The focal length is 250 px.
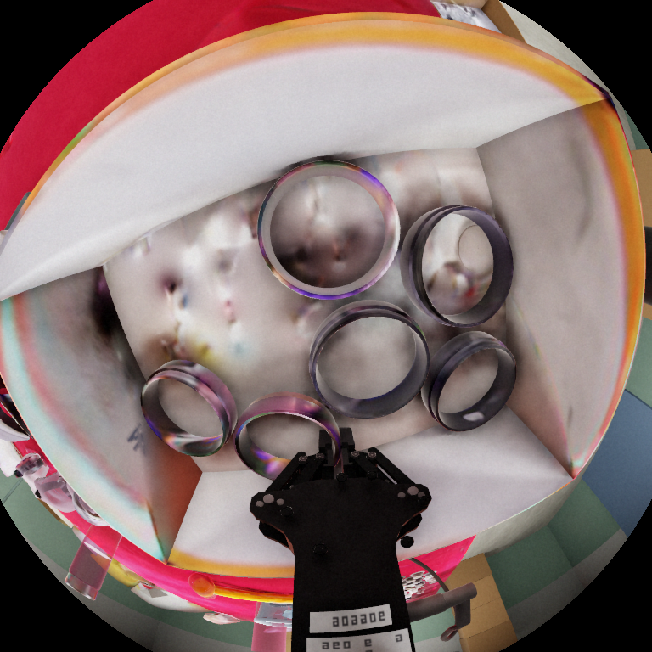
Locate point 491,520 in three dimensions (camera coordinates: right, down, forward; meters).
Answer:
(0.098, 0.115, 0.095)

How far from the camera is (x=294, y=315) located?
15.0 cm

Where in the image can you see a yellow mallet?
(205,587)

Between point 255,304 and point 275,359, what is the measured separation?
0.123ft

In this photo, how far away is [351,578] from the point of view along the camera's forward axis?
0.064m

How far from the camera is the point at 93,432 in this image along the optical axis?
0.099 meters

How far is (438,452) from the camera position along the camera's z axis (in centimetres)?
15.9

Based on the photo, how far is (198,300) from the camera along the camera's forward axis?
14.6cm

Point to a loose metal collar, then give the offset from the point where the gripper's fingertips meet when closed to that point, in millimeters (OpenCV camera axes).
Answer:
[272,467], offset (-47, 32, 0)

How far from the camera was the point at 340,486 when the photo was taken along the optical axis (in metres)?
0.113

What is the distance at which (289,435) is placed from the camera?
178mm

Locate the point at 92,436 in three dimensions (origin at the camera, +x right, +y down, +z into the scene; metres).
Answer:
(-0.141, 0.067, 0.097)

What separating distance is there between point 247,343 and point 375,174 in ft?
0.420

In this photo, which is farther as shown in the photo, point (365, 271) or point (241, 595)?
point (241, 595)

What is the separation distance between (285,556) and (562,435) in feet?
0.629

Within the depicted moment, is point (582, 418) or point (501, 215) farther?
point (501, 215)

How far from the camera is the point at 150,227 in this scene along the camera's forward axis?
0.379 feet

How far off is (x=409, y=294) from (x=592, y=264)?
105 millimetres
